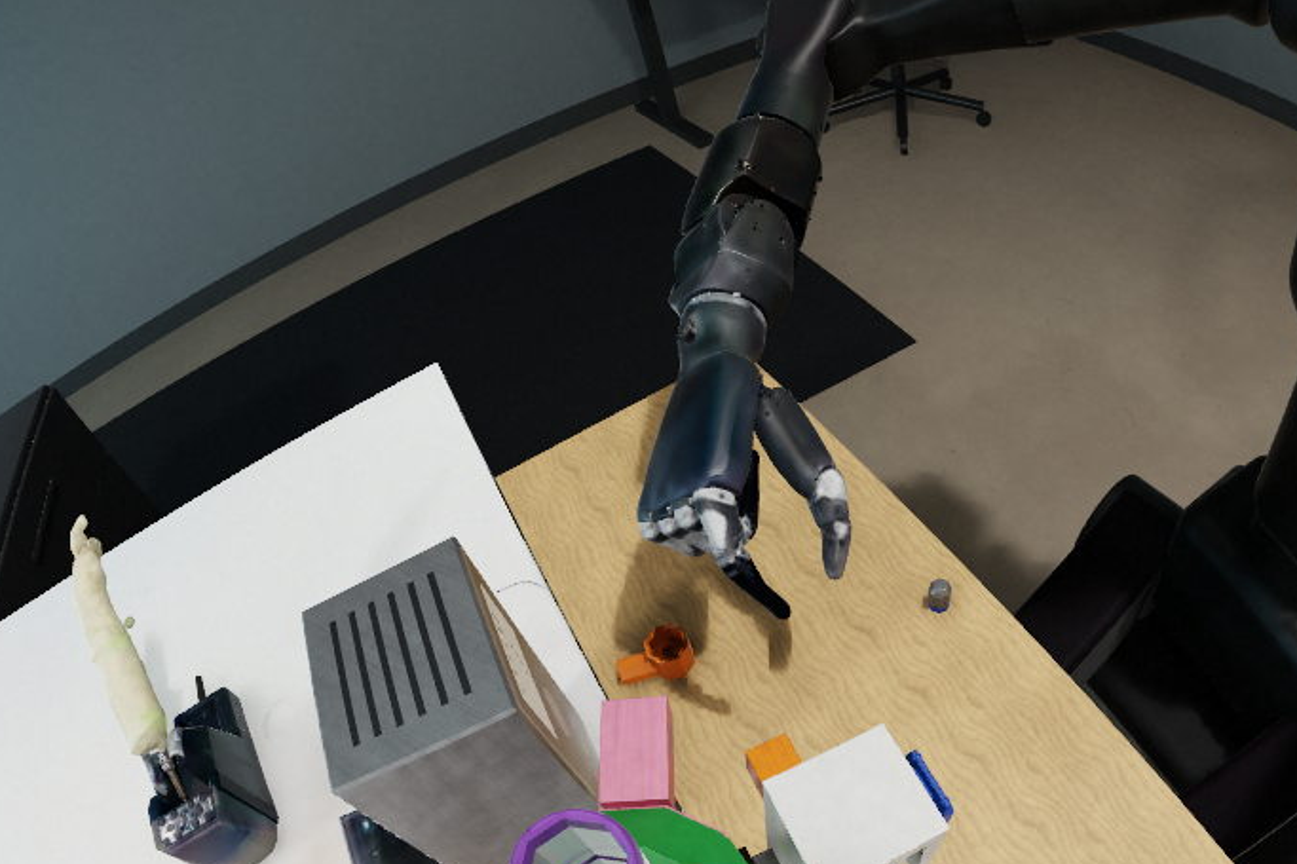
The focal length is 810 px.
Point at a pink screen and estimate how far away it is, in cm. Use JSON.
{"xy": [631, 773], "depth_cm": 19.5}
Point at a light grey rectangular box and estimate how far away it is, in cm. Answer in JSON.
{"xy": [902, 807], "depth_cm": 16.4}
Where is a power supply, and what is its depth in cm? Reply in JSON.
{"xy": [426, 684], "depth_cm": 36.0}
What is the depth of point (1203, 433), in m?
1.398
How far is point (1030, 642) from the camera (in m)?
0.509
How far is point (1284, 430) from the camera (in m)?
0.459
